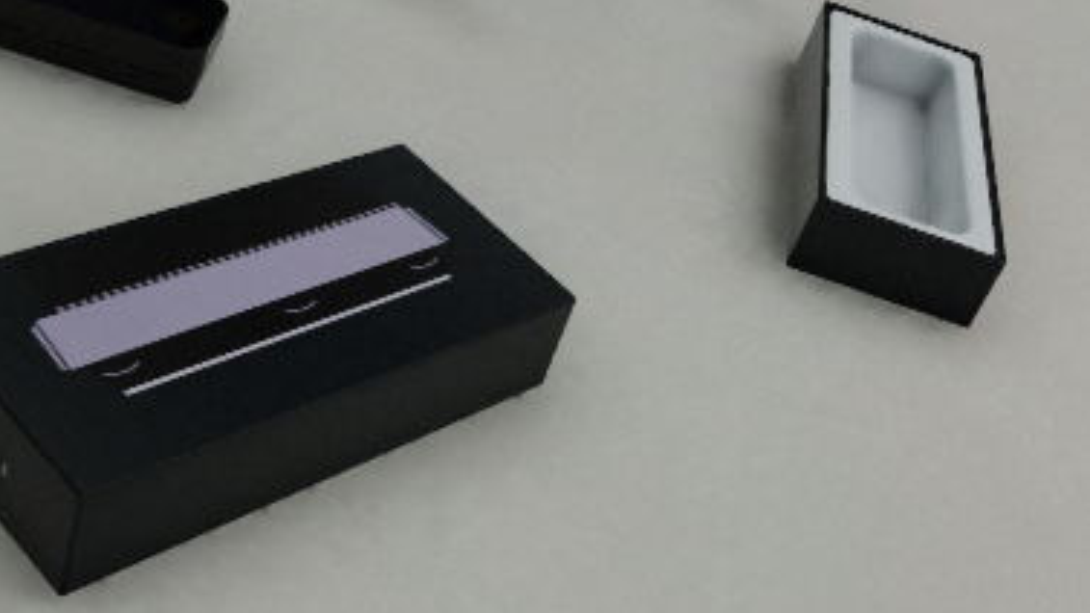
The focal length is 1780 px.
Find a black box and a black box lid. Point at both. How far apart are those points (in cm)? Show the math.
Black box: at (863, 122), depth ≈ 47.9 cm
Black box lid: at (281, 394), depth ≈ 29.6 cm
Difference in the image plane ≈ 13.9 cm
Depth difference = 47.9 − 29.6 = 18.3 cm
Distance = √(difference in the image plane² + depth difference²) = √(13.9² + 18.3²) = 23.0 cm
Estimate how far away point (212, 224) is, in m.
0.33
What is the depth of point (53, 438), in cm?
27.2
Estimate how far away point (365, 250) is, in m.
0.33
